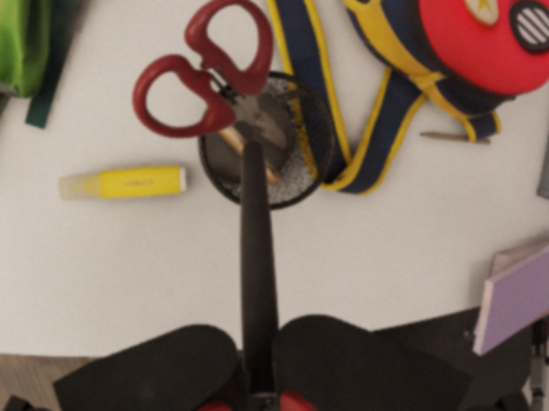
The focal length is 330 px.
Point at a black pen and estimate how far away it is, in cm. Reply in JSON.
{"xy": [257, 303], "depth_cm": 11.9}
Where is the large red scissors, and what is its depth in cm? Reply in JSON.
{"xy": [194, 39], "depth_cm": 12.1}
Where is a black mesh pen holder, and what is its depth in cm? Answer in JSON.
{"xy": [276, 156], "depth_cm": 30.1}
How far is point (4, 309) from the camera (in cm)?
27.4
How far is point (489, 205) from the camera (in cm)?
39.9
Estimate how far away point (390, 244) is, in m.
0.370
